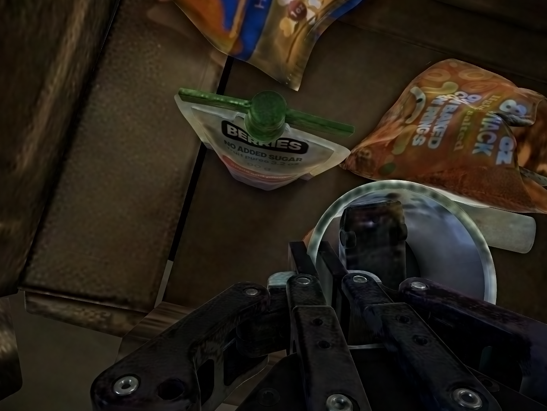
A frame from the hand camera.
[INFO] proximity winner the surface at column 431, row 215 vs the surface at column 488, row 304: surface at column 488, row 304
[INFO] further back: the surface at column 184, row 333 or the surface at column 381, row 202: surface at column 381, row 202
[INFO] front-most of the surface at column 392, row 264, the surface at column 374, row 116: surface at column 392, row 264
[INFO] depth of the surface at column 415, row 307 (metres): 0.118
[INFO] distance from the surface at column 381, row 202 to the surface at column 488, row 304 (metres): 0.071
